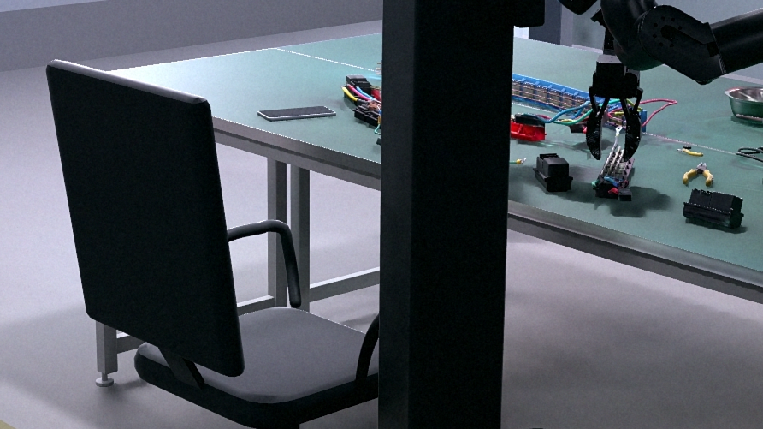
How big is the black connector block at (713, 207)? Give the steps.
Real span ≈ 10.2 cm
Edges: (683, 202), (744, 214)
Span in pixels = √((744 − 683)² + (214 − 202)²) = 62 px
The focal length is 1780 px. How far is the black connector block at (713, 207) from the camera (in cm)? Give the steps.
Depth = focal length × real span ÷ span in pixels = 1780 × 10.2 ÷ 62 = 292.8 cm
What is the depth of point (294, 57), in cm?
433.9
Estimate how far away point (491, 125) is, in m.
2.73
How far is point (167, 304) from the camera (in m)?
2.92
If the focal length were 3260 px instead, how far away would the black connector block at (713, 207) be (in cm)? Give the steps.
Depth = focal length × real span ÷ span in pixels = 3260 × 10.2 ÷ 62 = 536.3 cm
